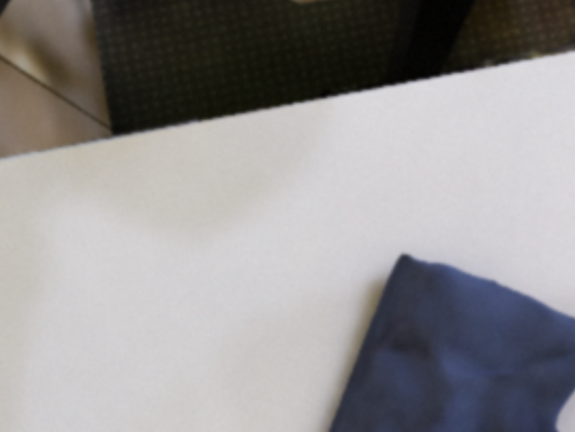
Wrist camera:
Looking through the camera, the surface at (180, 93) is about 1359 mm away.
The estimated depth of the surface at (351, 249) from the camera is 351 mm.
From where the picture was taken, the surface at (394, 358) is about 310 mm away.
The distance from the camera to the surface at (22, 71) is 997 mm.
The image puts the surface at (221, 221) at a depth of 362 mm.
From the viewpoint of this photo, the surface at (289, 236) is 356 mm away.
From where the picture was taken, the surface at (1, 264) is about 374 mm away.
